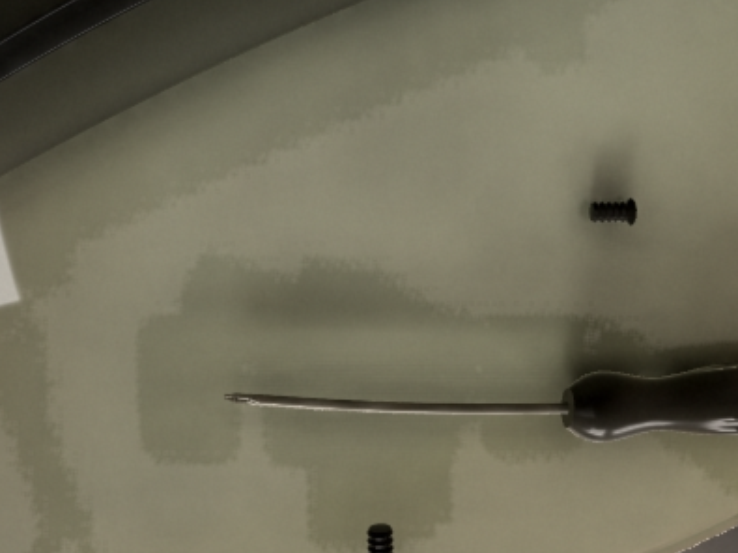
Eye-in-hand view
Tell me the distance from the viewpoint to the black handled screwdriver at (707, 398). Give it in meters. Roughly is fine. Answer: Roughly 0.13m
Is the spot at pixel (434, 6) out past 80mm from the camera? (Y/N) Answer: Y
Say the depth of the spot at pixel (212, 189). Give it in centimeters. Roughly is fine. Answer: Roughly 13cm
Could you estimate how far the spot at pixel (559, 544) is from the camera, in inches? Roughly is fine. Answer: Roughly 6in
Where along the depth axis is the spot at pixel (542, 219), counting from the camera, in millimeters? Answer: Roughly 135mm
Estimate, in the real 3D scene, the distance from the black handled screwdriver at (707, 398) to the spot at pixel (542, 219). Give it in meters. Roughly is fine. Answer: Roughly 0.06m
